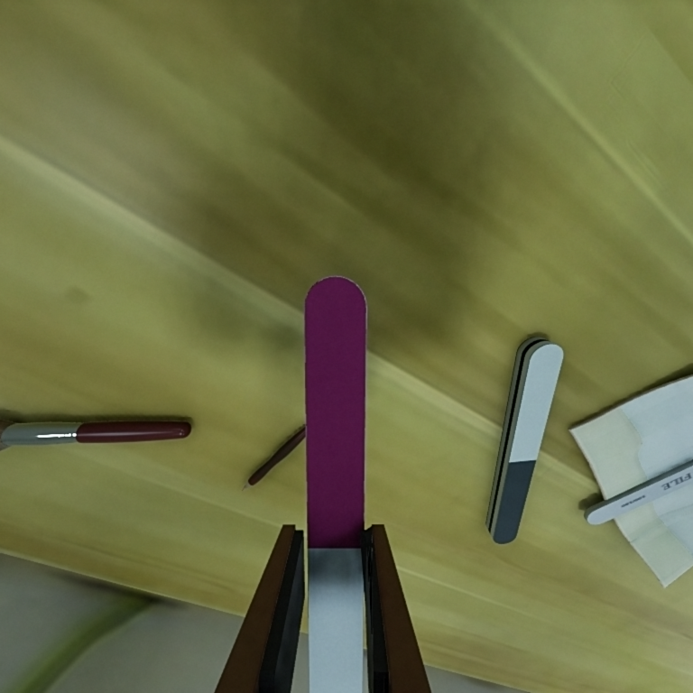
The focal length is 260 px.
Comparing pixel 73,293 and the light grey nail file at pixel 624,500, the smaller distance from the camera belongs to pixel 73,293.
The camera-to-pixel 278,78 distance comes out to 107 mm.
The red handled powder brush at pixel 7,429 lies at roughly 155 mm from the camera.
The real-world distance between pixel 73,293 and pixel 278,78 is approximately 148 mm.
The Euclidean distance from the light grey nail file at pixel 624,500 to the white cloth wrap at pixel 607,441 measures 67 mm.
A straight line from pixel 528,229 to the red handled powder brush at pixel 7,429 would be 320 mm long.
